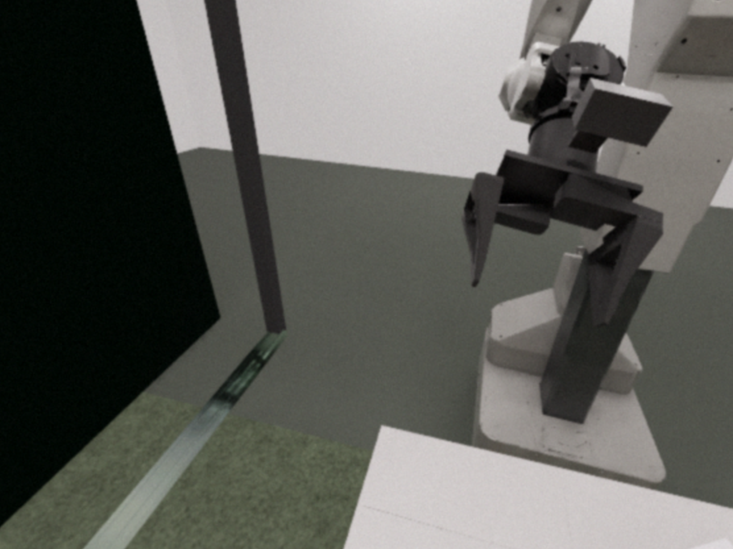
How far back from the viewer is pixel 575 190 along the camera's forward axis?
0.718 ft

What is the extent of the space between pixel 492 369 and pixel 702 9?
3.470 feet

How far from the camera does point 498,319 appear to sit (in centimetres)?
120.2

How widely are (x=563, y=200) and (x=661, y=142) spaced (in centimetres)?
55.6

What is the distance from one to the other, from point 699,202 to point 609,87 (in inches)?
25.95

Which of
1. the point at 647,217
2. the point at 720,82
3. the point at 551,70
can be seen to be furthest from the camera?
the point at 720,82

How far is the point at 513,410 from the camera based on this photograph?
1.034m

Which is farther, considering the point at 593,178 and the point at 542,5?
the point at 542,5

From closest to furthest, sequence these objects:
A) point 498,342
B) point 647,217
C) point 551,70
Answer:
point 647,217, point 551,70, point 498,342

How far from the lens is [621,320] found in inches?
29.94

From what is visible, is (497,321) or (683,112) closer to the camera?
(683,112)

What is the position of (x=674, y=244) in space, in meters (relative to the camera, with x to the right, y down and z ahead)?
(0.669, -0.061, 0.612)

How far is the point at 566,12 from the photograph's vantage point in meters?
0.540

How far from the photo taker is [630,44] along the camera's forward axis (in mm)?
592

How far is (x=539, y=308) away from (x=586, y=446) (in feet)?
1.363

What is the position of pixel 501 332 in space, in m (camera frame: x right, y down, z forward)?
(0.514, 0.198, 1.138)

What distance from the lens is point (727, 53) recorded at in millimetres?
420

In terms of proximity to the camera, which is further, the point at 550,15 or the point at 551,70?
the point at 550,15

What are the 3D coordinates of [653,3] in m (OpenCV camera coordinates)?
(0.556, -0.507, 0.510)

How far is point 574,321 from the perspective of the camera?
82.8 centimetres

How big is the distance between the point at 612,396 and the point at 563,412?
0.726 ft

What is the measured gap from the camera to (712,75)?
45.6 centimetres

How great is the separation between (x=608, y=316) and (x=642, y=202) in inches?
23.15
